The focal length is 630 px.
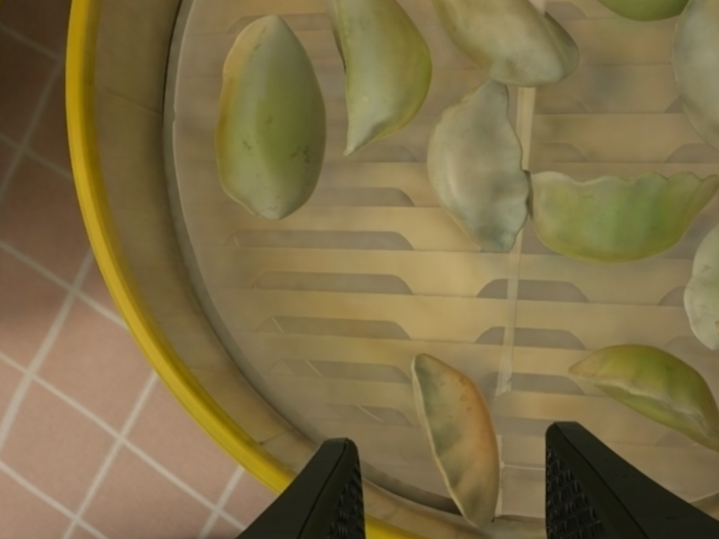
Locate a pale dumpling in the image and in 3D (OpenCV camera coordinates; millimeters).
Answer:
[464, 474], at (28, 55, 164)

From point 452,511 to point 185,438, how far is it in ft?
0.38

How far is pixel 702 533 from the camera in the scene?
0.227 ft

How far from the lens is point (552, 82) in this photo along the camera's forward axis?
0.16 metres

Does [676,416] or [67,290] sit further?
[67,290]

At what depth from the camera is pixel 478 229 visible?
0.17 metres

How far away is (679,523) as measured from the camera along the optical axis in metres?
0.07

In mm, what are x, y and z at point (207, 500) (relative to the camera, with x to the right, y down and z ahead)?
(-58, 89, 243)

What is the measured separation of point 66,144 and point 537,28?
190 millimetres

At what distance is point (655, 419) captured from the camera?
0.16 m

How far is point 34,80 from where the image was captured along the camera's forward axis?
26.6 centimetres

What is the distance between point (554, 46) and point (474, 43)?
21 millimetres

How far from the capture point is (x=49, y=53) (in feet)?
0.87

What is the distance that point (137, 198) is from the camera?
0.648ft

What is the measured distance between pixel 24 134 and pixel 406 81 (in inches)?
6.91

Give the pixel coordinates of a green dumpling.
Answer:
(620,203)

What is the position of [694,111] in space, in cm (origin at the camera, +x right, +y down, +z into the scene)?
(8.7, -4.1, 15.9)

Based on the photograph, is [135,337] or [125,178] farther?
[125,178]

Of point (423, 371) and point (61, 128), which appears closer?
point (423, 371)
